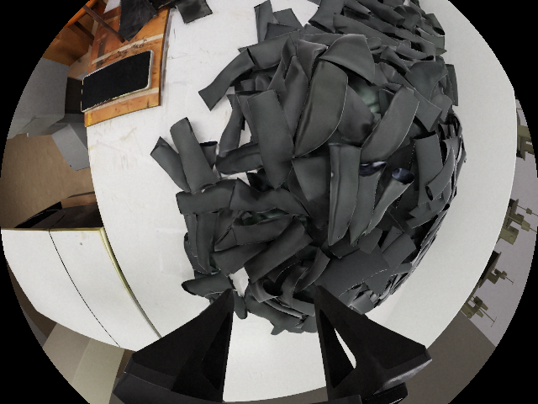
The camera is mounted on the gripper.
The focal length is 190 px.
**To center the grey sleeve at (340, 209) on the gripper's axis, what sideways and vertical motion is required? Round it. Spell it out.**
seven centimetres to the right / two centimetres up

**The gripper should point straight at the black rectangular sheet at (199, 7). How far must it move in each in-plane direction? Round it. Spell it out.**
thirteen centimetres to the left / thirty-six centimetres up

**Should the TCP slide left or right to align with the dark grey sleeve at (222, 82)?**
left

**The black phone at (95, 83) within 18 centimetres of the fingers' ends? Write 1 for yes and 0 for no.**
0

